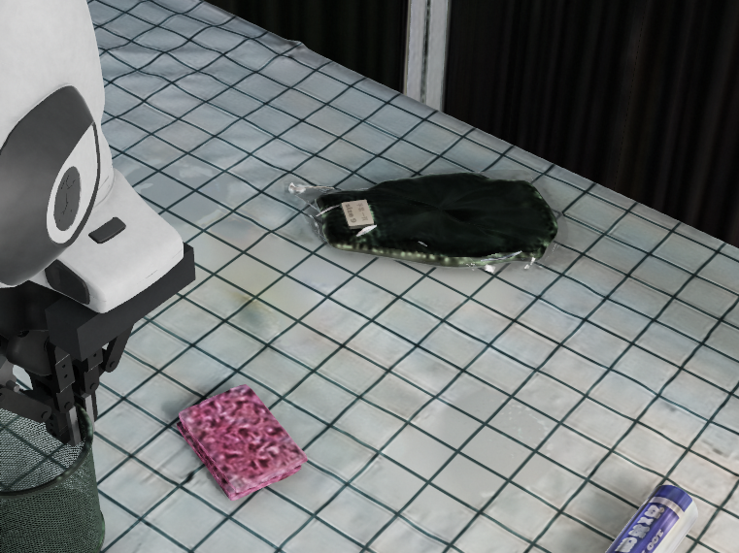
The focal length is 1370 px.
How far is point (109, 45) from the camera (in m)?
1.464
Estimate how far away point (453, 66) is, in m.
1.825
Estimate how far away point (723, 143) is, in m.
1.328
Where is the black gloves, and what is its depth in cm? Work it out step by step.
Position in the image: (472, 227)
Opposite edges: (311, 227), (564, 217)
Size in the image = sqrt((564 - 311)**2 + (227 - 217)**2) = 253 px
Real size ~ 23.4 cm
Distance = focal length * real size / size in the image = 1370 * 23.4 / 253 = 126.7 cm
